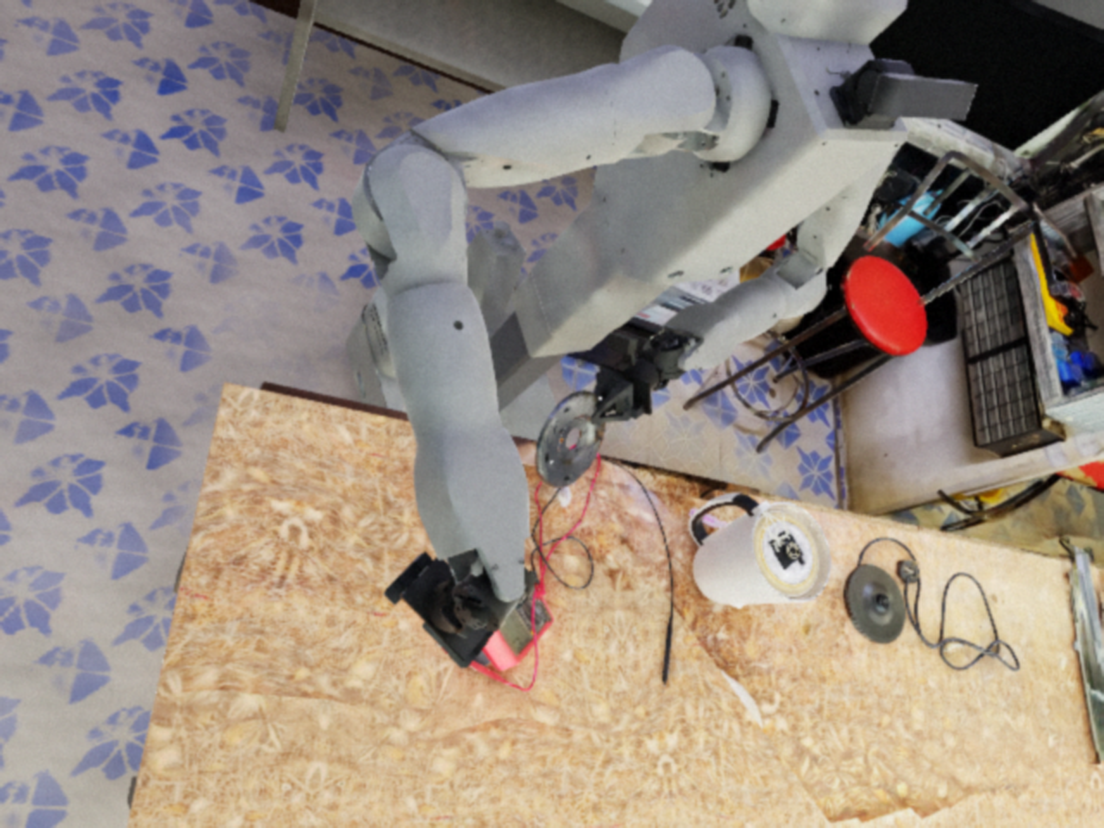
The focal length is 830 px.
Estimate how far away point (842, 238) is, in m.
1.56
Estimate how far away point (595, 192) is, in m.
1.51
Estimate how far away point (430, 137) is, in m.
0.92
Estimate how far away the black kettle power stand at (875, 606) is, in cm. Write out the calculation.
Real size: about 15.7 cm
Opposite edges: (856, 567), (892, 641)
Size in pixels = sqrt((892 - 856)^2 + (641 - 567)^2) = 82 px
Depth = focal length * real size / size in pixels = 830 * 15.7 / 82 = 158.9 cm
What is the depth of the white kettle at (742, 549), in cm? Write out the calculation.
Real size: about 22.7 cm
Opposite edges: (695, 554), (826, 541)
Size in pixels = sqrt((826 - 695)^2 + (554 - 541)^2) = 132 px
Depth = focal length * real size / size in pixels = 830 * 22.7 / 132 = 142.7 cm
